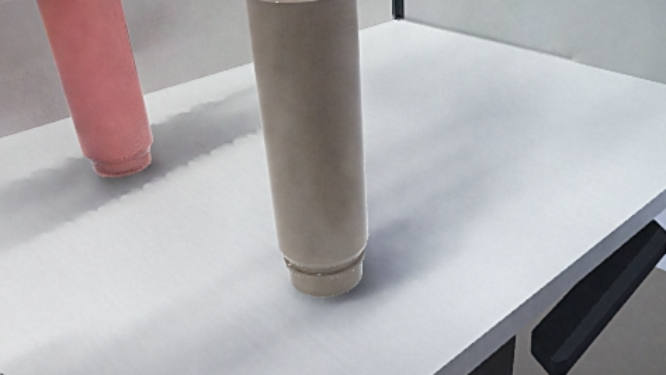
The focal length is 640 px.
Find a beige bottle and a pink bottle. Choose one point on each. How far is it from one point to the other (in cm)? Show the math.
Beige bottle: pixel (309, 139), depth ≈ 33.6 cm
Pink bottle: pixel (103, 37), depth ≈ 48.3 cm
Difference across the image ≈ 19.1 cm
Depth difference = 48.3 - 33.6 = 14.7 cm
Straight-line distance = sqrt(difference across the image^2 + depth difference^2) = sqrt(19.1^2 + 14.7^2) = 24.1 cm
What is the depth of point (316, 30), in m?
0.309
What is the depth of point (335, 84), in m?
0.326
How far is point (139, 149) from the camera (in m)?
0.539
